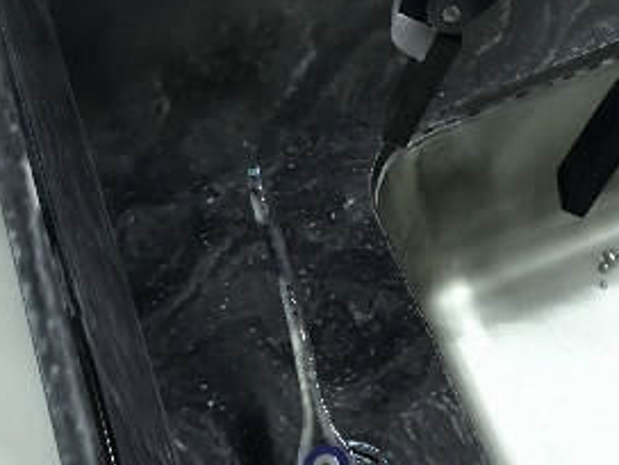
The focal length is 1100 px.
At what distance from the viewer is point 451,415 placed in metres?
0.442

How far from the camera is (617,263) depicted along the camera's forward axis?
61.1 centimetres

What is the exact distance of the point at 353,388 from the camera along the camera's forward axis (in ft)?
1.494

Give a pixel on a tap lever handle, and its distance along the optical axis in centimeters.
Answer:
[319, 447], 37.7 centimeters

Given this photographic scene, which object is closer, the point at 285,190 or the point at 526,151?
the point at 285,190

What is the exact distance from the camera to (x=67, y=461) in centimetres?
35.1

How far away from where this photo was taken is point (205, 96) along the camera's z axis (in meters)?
0.541

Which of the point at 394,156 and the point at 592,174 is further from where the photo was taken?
the point at 394,156

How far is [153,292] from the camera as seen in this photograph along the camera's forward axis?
493 millimetres

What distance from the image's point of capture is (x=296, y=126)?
523mm

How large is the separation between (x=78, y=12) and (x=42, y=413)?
286 mm

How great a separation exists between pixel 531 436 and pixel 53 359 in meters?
0.295

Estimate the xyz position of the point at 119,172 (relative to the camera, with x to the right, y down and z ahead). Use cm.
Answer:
(-8.9, -2.9, 52.8)

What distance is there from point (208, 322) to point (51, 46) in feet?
0.540

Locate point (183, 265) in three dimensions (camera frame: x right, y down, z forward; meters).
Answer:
(-0.056, 0.015, 0.498)

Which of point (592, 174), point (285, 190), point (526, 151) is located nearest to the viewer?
point (592, 174)

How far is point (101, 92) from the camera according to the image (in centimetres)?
55.3

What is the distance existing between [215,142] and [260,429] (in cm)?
14.5
